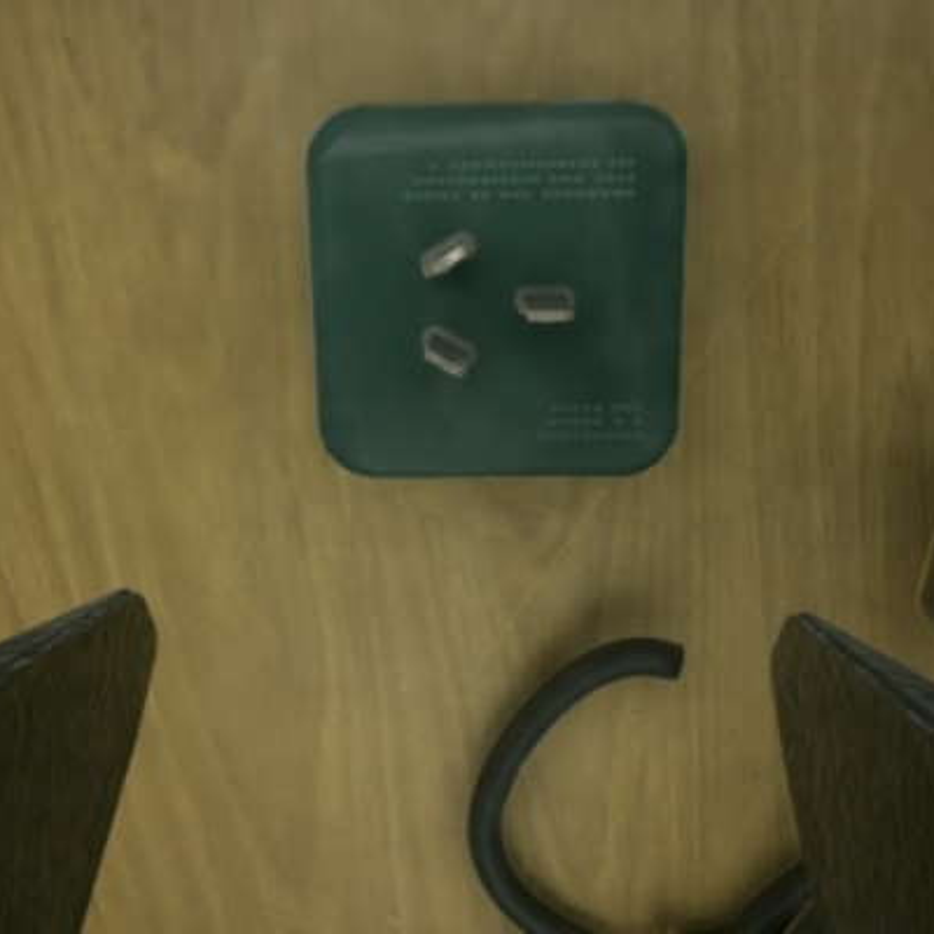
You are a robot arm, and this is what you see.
**What's the camera depth reading for the dark green travel adapter? Answer in a sentence.**
The dark green travel adapter sits about 149mm away.

**How about the dark green travel adapter, does it exceed 35mm across? Reply YES or NO.**
YES

